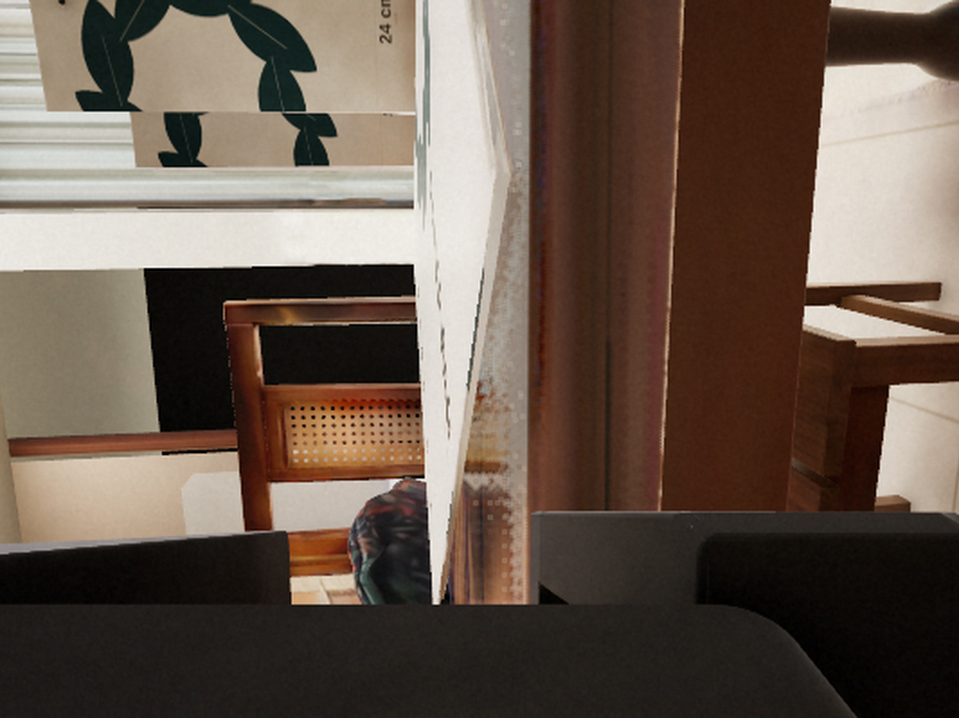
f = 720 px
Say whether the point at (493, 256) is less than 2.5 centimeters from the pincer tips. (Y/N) N
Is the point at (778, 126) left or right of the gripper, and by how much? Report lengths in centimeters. right by 13
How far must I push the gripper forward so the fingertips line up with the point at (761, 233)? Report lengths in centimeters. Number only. 17
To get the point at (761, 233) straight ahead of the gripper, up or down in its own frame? up
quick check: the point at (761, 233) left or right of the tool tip right
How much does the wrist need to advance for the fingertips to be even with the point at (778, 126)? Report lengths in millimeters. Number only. 173
